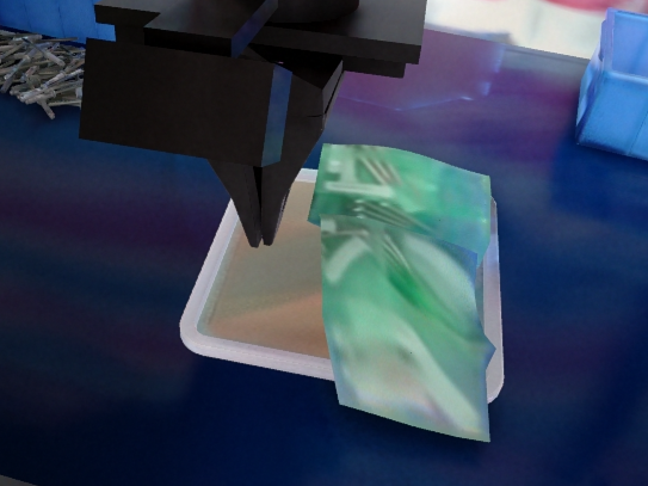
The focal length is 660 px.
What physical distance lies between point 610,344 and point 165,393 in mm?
191

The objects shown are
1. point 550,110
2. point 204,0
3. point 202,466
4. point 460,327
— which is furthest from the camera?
point 550,110

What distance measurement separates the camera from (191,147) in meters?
0.142

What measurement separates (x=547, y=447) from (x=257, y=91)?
0.185m

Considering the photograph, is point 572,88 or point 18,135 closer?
point 18,135

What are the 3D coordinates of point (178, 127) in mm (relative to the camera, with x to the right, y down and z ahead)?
(-32, -25, 142)

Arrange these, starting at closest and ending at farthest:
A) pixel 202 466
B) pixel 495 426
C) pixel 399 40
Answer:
pixel 399 40
pixel 202 466
pixel 495 426

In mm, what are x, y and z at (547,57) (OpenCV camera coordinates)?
(163, -135, 485)

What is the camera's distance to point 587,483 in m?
0.242

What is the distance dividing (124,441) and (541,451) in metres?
0.155

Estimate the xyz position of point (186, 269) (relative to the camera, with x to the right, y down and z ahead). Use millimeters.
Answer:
(-64, 12, 303)

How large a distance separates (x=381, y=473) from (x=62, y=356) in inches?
5.29

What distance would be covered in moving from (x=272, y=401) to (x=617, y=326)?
15.9cm

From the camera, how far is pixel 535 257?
12.90 inches

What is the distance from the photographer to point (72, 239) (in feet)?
1.022

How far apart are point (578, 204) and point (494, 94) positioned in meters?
0.114

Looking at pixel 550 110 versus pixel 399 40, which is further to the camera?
pixel 550 110

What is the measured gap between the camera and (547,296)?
309 millimetres

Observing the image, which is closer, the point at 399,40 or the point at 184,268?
the point at 399,40

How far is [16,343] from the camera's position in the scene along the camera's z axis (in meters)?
0.265

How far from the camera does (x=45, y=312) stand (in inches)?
10.96

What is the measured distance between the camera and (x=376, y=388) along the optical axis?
0.808 feet

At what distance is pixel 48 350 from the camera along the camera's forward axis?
264 millimetres
